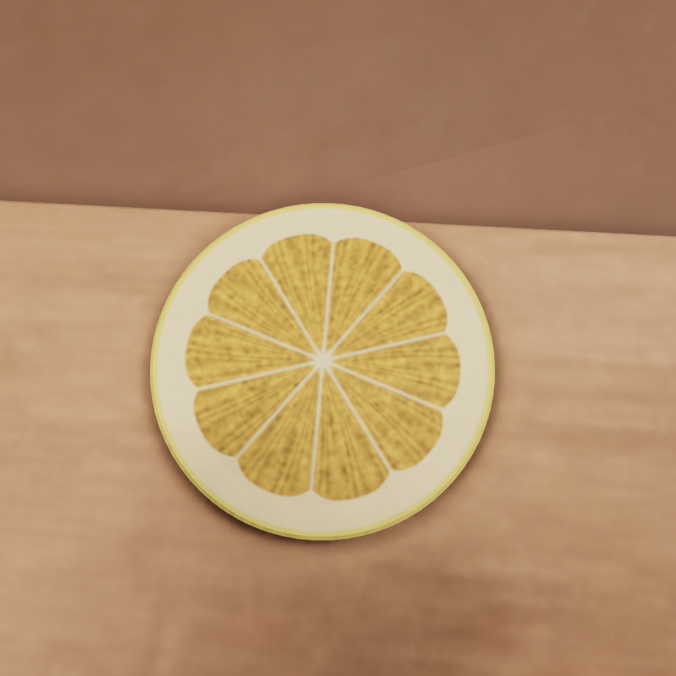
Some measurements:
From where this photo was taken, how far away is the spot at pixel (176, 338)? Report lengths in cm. It's about 11.4 centimeters away.
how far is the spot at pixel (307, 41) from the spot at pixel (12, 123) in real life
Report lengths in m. roughly 0.068 meters
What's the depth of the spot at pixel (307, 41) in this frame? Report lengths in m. 0.155 meters from the camera.
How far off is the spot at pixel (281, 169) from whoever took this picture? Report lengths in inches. It's roughly 5.8 inches from the lens.
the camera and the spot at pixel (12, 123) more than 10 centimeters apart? Yep.
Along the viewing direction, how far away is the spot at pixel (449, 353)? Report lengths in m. The spot at pixel (449, 353) sits about 0.114 meters away.
